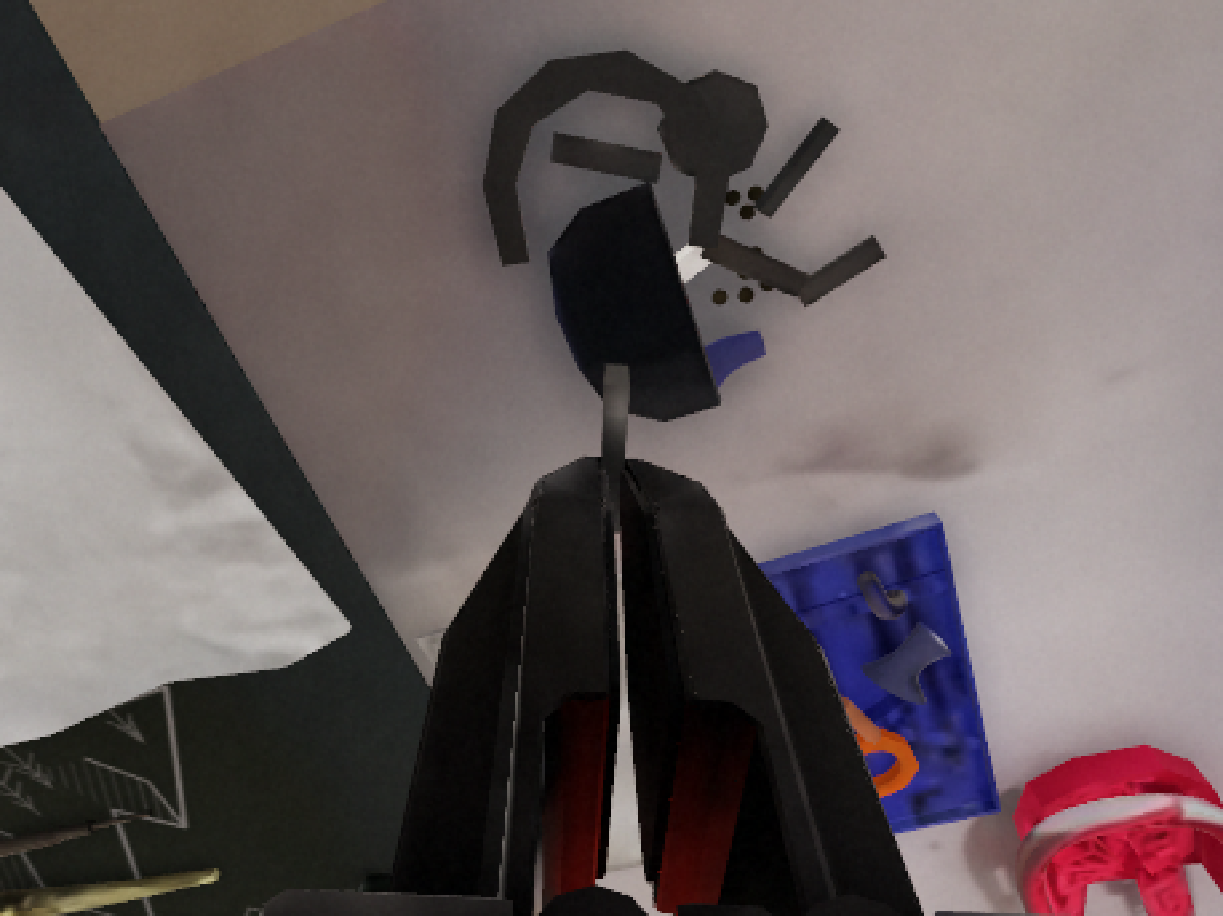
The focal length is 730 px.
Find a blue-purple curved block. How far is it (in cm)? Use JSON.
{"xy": [722, 364], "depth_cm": 16.8}
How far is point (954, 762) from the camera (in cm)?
24.1
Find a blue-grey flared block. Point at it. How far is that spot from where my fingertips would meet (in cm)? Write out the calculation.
Where the fingertips would meet: pixel (611, 471), depth ≈ 10.8 cm
Blue-grey flared block: pixel (906, 679), depth ≈ 20.5 cm
Forward = object depth − fingertip depth = 20.5 − 10.8 = 9.7 cm
Right of the fingertips ≈ 9.0 cm
Down from the fingertips ≈ 6.6 cm
Distance = √(forward² + right² + down²) = √(9.7² + 9.0² + 6.6²) = 14.8 cm
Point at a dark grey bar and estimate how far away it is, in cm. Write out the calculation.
Position in the image: (602, 158)
Edges: (553, 146), (659, 168)
Span in the image = √((659 − 553)² + (168 − 146)²) = 108 px
True span ≈ 2.3 cm
Depth = focal length × true span ÷ span in the image = 730 × 2.3 ÷ 108 = 15.5 cm
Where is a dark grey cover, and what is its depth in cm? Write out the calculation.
Position in the image: (738, 97)
Edges: (715, 69), (755, 156)
Span in the image = √((755 − 715)² + (156 − 69)²) = 96 px
True span ≈ 1.9 cm
Depth = focal length × true span ÷ span in the image = 730 × 1.9 ÷ 96 = 14.4 cm
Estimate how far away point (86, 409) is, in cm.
18.5
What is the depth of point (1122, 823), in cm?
21.0
